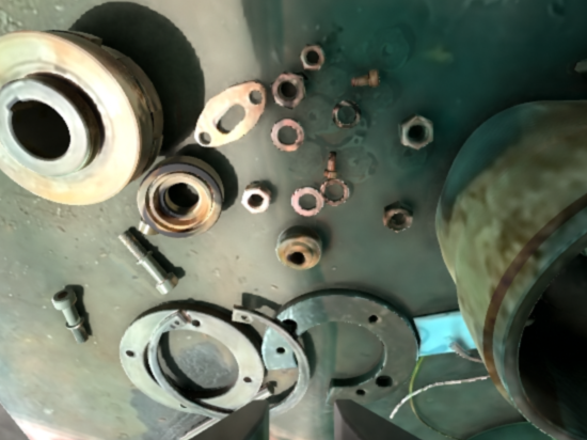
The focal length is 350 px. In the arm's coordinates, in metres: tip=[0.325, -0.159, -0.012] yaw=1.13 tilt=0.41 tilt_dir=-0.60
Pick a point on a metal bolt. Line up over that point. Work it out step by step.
Metal bolt: at (67, 304)
Spot straight below the gripper: (311, 242)
Offset right in the image ≈ -0.125 m
Offset up in the image ≈ -0.042 m
Image right, in the arm's axes = (cos(yaw), sin(yaw)) = (cos(1.13), sin(1.13)) = (0.427, 0.904)
Image up, in the arm's axes = (-sin(yaw), cos(yaw)) = (-0.904, 0.427)
Move = offset right × image right + offset up × image up = -0.125 × (0.427, 0.904) + (-0.042) × (-0.904, 0.427) = (-0.015, -0.131) m
Target = tip + move = (0.325, -0.159) + (-0.015, -0.131) = (0.310, -0.290) m
Distance to move = √((-0.015)² + (-0.131)²) = 0.132 m
Already lined up (within 0.02 m)? 0.132 ≥ 0.02, so no
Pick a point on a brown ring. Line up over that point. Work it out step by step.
Brown ring: at (170, 214)
Spot straight below the gripper: (311, 242)
Offset right in the image ≈ -0.060 m
Offset up in the image ≈ 0.015 m
Image right, in the arm's axes = (cos(yaw), sin(yaw)) = (cos(1.13), sin(1.13)) = (0.427, 0.904)
Image up, in the arm's axes = (-sin(yaw), cos(yaw)) = (-0.904, 0.427)
Move = offset right × image right + offset up × image up = -0.060 × (0.427, 0.904) + 0.015 × (-0.904, 0.427) = (-0.039, -0.048) m
Target = tip + move = (0.325, -0.159) + (-0.039, -0.048) = (0.286, -0.207) m
Distance to move = √((-0.039)² + (-0.048)²) = 0.062 m
Already lined up (within 0.02 m)? 0.062 ≥ 0.02, so no
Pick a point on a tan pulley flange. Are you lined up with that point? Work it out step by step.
Tan pulley flange: at (48, 97)
Spot straight below the gripper: (311, 242)
Offset right in the image ≈ -0.079 m
Offset up in the image ≈ 0.068 m
Image right, in the arm's axes = (cos(yaw), sin(yaw)) = (cos(1.13), sin(1.13)) = (0.427, 0.904)
Image up, in the arm's axes = (-sin(yaw), cos(yaw)) = (-0.904, 0.427)
Move = offset right × image right + offset up × image up = -0.079 × (0.427, 0.904) + 0.068 × (-0.904, 0.427) = (-0.095, -0.042) m
Target = tip + move = (0.325, -0.159) + (-0.095, -0.042) = (0.230, -0.201) m
Distance to move = √((-0.095)² + (-0.042)²) = 0.104 m
Lined up (within 0.02 m)? 0.104 ≥ 0.02, so no
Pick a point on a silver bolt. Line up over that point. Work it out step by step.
Silver bolt: at (164, 285)
Spot straight below the gripper: (311, 242)
Offset right in the image ≈ -0.070 m
Offset up in the image ≈ -0.027 m
Image right, in the arm's axes = (cos(yaw), sin(yaw)) = (cos(1.13), sin(1.13)) = (0.427, 0.904)
Image up, in the arm's axes = (-sin(yaw), cos(yaw)) = (-0.904, 0.427)
Move = offset right × image right + offset up × image up = -0.070 × (0.427, 0.904) + (-0.027) × (-0.904, 0.427) = (-0.005, -0.075) m
Target = tip + move = (0.325, -0.159) + (-0.005, -0.075) = (0.320, -0.234) m
Distance to move = √((-0.005)² + (-0.075)²) = 0.075 m
Already lined up (within 0.02 m)? 0.075 ≥ 0.02, so no
